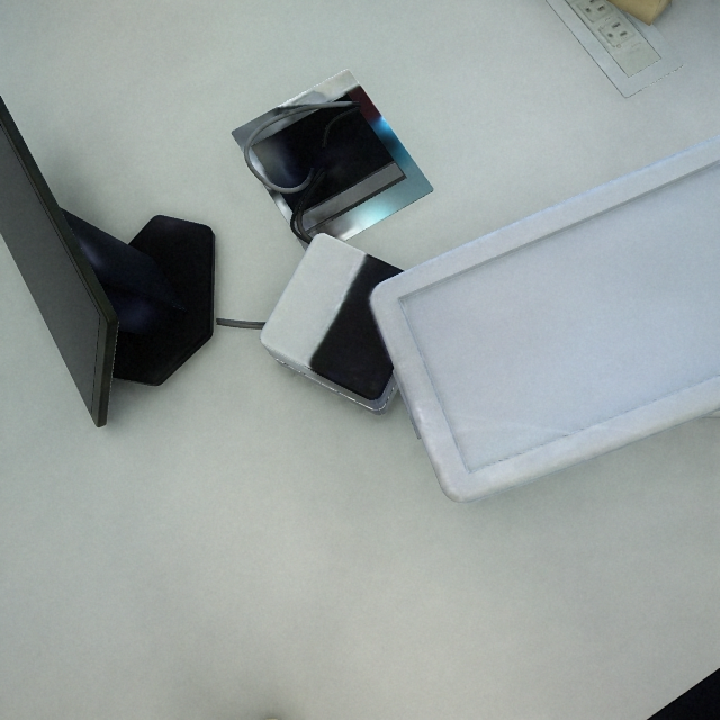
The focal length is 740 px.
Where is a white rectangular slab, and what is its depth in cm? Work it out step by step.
Position in the image: (491, 407)
Edge pixels: (538, 212), (633, 444)
Size in the image = sqrt((633 - 538)^2 + (444 - 212)^2) = 251 px
Real size ≈ 20.4 cm
Distance = focal length * real size / size in the image = 740 * 20.4 / 251 = 60.1 cm
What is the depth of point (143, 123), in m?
0.794
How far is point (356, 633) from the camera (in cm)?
64.7
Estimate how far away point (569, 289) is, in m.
0.604
